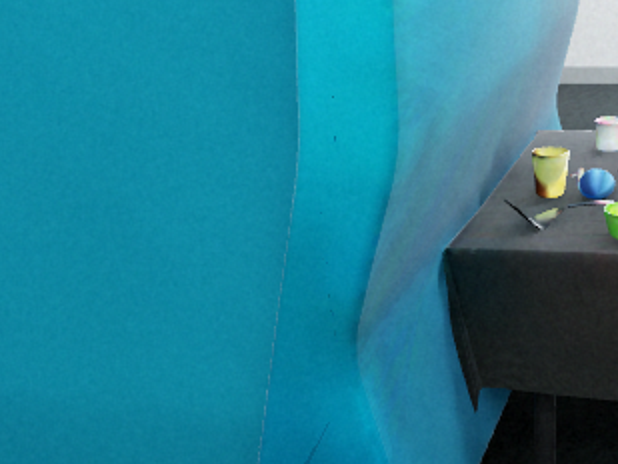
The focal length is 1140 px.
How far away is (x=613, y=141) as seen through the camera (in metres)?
2.631

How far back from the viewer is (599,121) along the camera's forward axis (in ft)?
8.781

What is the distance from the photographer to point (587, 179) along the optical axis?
2.231m

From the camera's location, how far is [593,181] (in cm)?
222.4

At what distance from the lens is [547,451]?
2175 millimetres

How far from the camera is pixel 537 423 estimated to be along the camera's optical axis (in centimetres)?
217.0

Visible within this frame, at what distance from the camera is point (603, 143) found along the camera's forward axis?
264.1 cm

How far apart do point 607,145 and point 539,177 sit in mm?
435

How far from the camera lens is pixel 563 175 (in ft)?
7.451

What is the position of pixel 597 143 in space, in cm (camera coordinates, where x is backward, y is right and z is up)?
(-265.9, 67.2, 20.6)

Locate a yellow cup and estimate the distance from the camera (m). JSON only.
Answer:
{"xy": [549, 159], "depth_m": 2.253}

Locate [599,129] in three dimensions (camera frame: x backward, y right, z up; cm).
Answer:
(-264.5, 67.3, 23.8)
